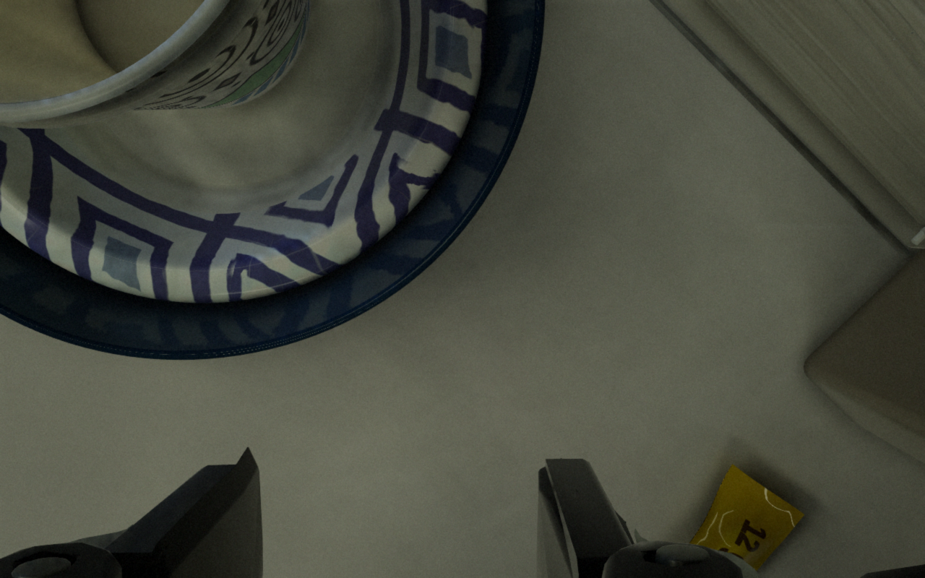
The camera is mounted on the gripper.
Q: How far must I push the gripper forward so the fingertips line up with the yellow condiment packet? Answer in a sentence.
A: The forward offset of the yellow condiment packet from the gripper's fingertips along the gripper's pointing direction is 156 millimetres.
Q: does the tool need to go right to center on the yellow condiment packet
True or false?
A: true
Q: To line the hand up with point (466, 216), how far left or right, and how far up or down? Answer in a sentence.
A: The horizontal and vertical correction to target point (466, 216) is 9 millimetres right and 44 millimetres up.
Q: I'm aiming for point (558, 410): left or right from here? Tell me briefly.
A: Point (558, 410) is positioned to the gripper's right.
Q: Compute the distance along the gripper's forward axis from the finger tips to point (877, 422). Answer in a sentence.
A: Ignoring sideways offset, point (877, 422) is ahead of the fingertips along the approach axis by 124 millimetres.
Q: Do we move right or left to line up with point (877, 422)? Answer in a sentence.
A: To bring the tool in line with point (877, 422), nudge it right.
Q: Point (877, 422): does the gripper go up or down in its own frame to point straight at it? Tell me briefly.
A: It's down in the gripper's frame.
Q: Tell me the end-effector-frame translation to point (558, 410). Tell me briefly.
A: Go 40 millimetres right, 19 millimetres down and 166 millimetres forward.
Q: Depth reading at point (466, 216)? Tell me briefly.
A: The photo places point (466, 216) at a depth of 213 millimetres.
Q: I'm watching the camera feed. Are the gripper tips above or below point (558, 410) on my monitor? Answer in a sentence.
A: In the picture, the gripper tips are below point (558, 410).
